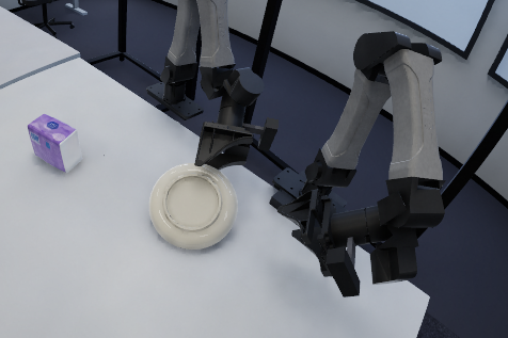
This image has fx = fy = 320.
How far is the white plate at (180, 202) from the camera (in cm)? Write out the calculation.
Physical size ≈ 17.5 cm
Edge pixels: (149, 206), (237, 206)
Size in the image = 237 − 149 = 88 px
Distance from the camera = focal length × physical size ÷ size in the image = 320 × 17.5 ÷ 88 = 63.6 cm
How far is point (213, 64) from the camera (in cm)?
65.6
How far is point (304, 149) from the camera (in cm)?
215.7
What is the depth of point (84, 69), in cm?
103.0
